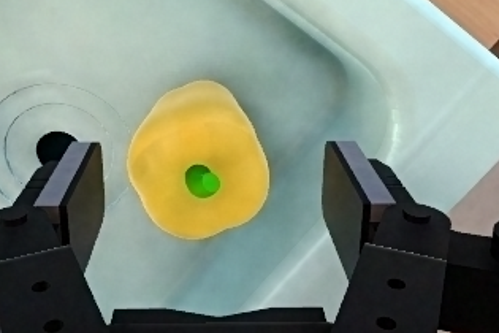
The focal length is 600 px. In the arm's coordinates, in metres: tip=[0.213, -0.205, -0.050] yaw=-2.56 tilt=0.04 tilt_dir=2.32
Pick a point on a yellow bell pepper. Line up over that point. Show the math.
Yellow bell pepper: pixel (216, 157)
Where the gripper would land: (212, 143)
Error right in the image ≈ 0.002 m
Error up in the image ≈ -0.005 m
Image right, in the arm's axes = (cos(yaw), sin(yaw)) = (cos(-2.56), sin(-2.56)) = (-0.836, -0.549)
Image up, in the arm's axes = (-sin(yaw), cos(yaw)) = (0.549, -0.836)
Move = error right × image right + error up × image up = 0.002 × (-0.836, -0.549) + (-0.005) × (0.549, -0.836) = (-0.004, 0.003) m
New position = tip + move = (0.213, -0.205) + (-0.004, 0.003) = (0.209, -0.202) m
Distance to move = √((-0.004)² + 0.003²) = 0.005 m
Already lined up (within 0.02 m)? 0.005 < 0.02, so yes
